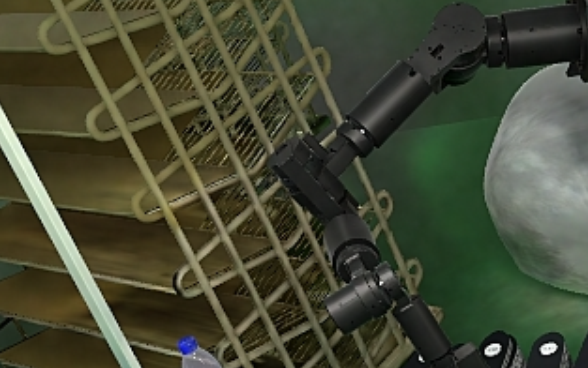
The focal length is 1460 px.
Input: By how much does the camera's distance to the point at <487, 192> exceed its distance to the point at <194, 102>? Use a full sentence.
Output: The distance from the camera to the point at <487, 192> minus the distance to the point at <194, 102> comes out to 0.62 meters.
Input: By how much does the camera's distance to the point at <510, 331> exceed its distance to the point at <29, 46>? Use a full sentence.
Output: The distance from the camera to the point at <510, 331> minus the distance to the point at <29, 46> comes out to 0.87 meters.
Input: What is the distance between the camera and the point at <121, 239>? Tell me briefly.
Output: The depth of the point at <121, 239> is 3.55 meters.
